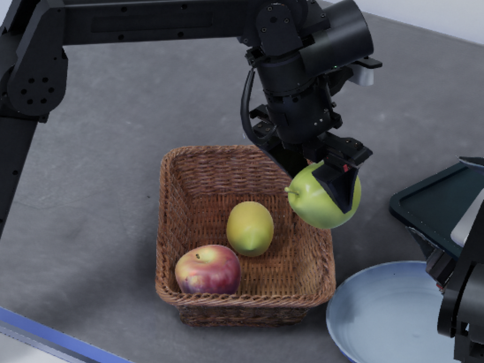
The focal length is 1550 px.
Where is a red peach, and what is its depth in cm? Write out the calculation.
Pixel: (220, 276)
Endpoints: (174, 268), (241, 270)
Apparent size = sqrt((241 - 174)**2 + (270 - 268)**2) = 67 px
Physical size ~ 7.4 cm
Depth = focal length * physical size / apparent size = 1550 * 7.4 / 67 = 171.2 cm
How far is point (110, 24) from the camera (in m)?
1.482
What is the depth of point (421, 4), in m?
2.182
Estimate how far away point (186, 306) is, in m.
1.720
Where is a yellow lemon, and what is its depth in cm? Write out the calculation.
Pixel: (254, 235)
Endpoints: (249, 201), (249, 257)
Apparent size = 257 - 201 = 56 px
Physical size ~ 6.7 cm
Depth = focal length * physical size / apparent size = 1550 * 6.7 / 56 = 185.4 cm
